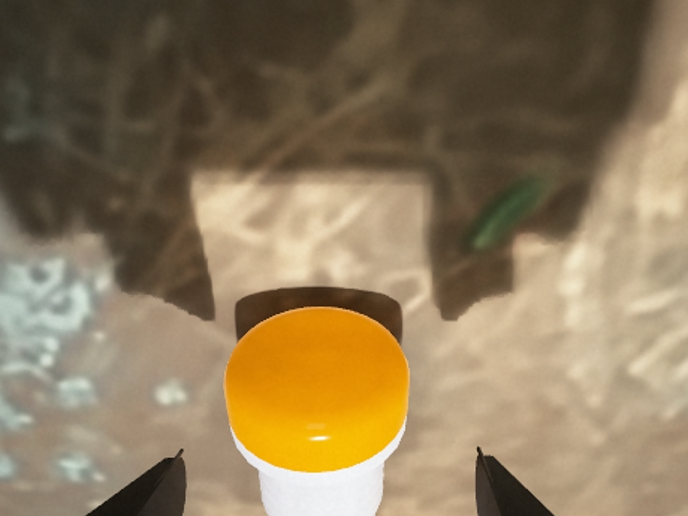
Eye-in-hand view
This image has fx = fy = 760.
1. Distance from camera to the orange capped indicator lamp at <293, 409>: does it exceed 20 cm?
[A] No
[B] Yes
[A]
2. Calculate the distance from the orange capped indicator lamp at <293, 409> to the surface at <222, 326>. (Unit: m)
0.029 m.
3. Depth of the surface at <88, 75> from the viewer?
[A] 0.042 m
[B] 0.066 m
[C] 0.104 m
[C]
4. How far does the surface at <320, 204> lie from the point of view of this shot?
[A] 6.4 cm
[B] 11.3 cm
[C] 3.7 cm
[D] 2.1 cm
[B]
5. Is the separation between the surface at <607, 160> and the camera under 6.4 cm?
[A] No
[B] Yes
[A]
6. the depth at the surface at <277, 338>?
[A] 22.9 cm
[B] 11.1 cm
[B]
